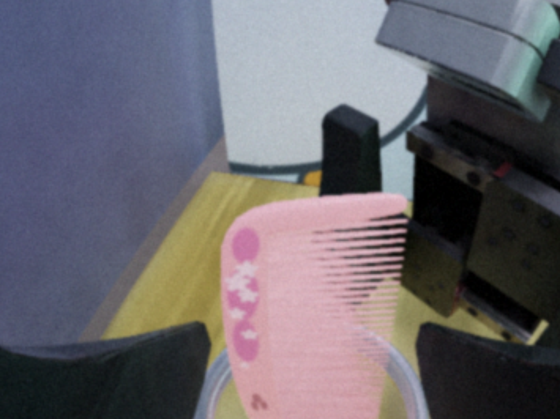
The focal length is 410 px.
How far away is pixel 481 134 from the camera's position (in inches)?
4.82

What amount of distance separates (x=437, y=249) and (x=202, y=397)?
0.344ft

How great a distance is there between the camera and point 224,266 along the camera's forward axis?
10.6 centimetres

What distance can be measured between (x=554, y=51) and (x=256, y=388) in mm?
140

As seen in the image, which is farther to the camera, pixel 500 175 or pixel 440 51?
pixel 500 175

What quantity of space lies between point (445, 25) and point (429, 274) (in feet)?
0.397

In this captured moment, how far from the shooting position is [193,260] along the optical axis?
34.7 cm

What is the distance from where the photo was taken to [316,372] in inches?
5.32

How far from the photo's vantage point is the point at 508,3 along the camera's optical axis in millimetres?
69

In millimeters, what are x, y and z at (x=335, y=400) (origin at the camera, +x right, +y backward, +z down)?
(20, -146, 74)

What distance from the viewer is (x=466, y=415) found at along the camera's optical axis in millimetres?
74

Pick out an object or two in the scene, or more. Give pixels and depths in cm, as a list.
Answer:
- pink comb [292,330]: 12.0 cm

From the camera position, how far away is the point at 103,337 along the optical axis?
290 mm

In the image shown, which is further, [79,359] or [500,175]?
[500,175]

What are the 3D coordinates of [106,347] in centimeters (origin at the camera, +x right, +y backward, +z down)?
(-3.3, -7.2, 2.6)

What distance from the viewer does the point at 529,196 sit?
0.102 m

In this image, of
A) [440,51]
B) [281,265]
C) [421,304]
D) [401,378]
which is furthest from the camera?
[421,304]

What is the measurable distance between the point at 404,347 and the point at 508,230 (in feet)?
0.597
